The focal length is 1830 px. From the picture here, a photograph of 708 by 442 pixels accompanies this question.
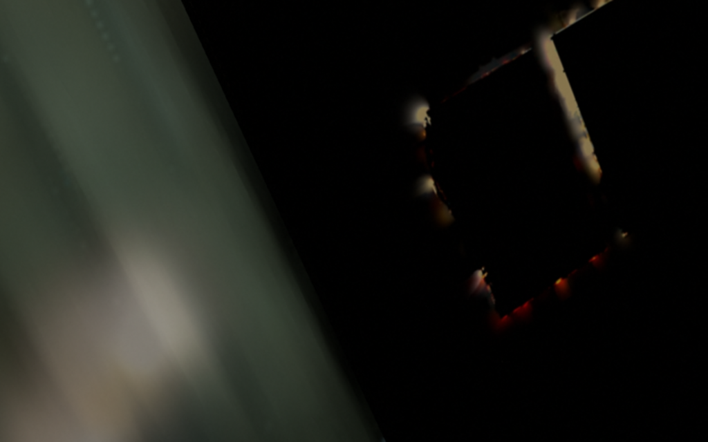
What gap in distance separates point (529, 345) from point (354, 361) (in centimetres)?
45.4

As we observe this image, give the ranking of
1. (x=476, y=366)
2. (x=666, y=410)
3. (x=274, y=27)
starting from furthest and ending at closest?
1. (x=666, y=410)
2. (x=476, y=366)
3. (x=274, y=27)

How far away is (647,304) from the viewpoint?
4365mm

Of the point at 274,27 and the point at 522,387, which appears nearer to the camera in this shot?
the point at 274,27

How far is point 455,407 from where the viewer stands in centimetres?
416.5

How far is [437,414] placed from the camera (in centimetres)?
414.6

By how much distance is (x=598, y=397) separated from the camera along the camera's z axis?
4.343 meters

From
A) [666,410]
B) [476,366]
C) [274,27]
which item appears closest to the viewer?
[274,27]

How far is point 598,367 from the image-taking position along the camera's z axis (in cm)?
432.8

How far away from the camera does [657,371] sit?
173.70 inches

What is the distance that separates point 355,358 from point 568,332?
0.558 meters

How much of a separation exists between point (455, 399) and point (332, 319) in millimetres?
383

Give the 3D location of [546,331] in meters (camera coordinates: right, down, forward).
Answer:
(0.447, 0.258, 4.244)

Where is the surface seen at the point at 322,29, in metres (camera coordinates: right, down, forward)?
(-0.066, -0.405, 3.856)

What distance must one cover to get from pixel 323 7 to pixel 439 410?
3.162 feet

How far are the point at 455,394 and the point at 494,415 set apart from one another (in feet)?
0.405

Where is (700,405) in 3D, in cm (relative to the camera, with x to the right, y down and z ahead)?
(85.2, 45.3, 449.1)

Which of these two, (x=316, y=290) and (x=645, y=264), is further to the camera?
(x=645, y=264)

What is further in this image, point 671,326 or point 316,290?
point 671,326

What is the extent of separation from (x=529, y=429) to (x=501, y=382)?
14.6 centimetres

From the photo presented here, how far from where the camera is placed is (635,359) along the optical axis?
4.375 meters

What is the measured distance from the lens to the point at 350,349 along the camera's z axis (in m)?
4.018

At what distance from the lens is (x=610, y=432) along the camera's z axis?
4376mm
